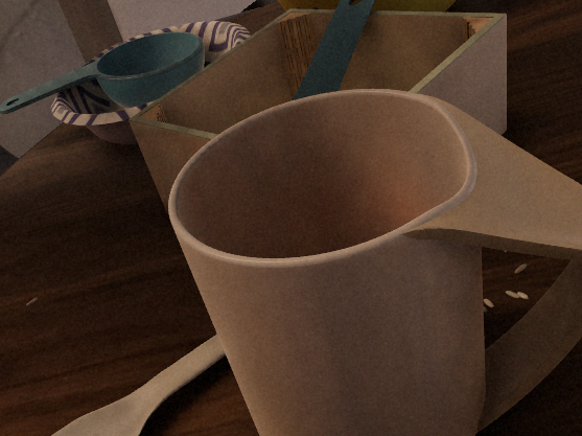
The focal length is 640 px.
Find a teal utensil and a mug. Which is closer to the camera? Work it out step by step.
Teal utensil: pixel (352, 19), depth ≈ 33.6 cm
Mug: pixel (300, 304), depth ≈ 14.5 cm
Depths: 14.5 < 33.6
Closer: mug
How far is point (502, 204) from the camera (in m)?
0.148
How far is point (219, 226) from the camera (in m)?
0.200
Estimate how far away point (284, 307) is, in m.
0.147
